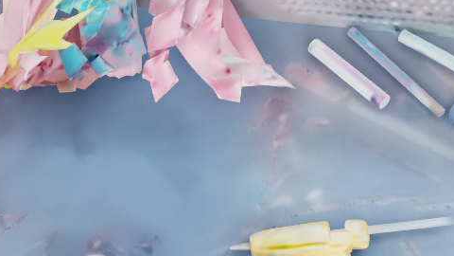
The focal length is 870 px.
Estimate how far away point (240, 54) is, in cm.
91.5
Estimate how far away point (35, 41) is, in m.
0.814
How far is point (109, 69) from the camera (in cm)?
81.5
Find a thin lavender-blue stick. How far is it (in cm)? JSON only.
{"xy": [362, 44], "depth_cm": 90.6}
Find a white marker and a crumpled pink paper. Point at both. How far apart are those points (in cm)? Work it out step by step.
White marker: at (364, 86), depth ≈ 86.6 cm
Crumpled pink paper: at (203, 27), depth ≈ 86.8 cm
Offset in the image plane ≈ 17.0 cm
Depth offset = 86.8 - 86.6 = 0.2 cm
Distance = √(offset in the image plane² + depth offset²) = √(17.0² + 0.2²) = 17.0 cm
